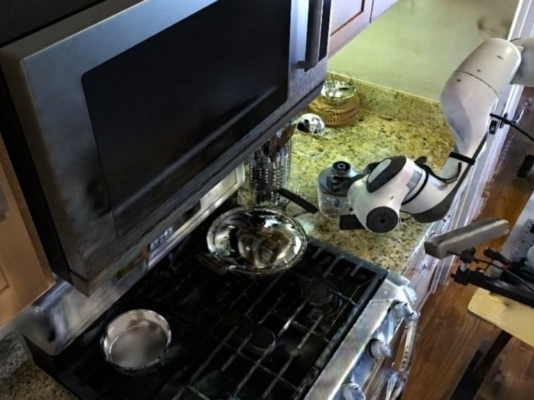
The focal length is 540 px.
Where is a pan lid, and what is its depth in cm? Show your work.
Position in the image: (253, 232)
Endpoints: (206, 240), (305, 240)
Apparent size = 305 - 206 = 99 px
Physical size ≈ 27.3 cm
Depth = focal length × physical size / apparent size = 540 × 27.3 / 99 = 148.9 cm
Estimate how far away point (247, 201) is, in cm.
176.0
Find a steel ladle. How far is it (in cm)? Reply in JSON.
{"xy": [312, 121], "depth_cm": 165.9}
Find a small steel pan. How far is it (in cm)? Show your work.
Position in the image: (136, 342)
Endpoints: (112, 366), (162, 316)
Apparent size = √((162 - 112)² + (366 - 316)²) = 71 px
Physical size ≈ 16.8 cm
Depth = focal length × physical size / apparent size = 540 × 16.8 / 71 = 127.8 cm
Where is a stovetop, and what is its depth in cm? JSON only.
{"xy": [319, 363], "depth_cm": 127.8}
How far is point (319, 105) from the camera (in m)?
2.033
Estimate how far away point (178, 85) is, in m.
0.819
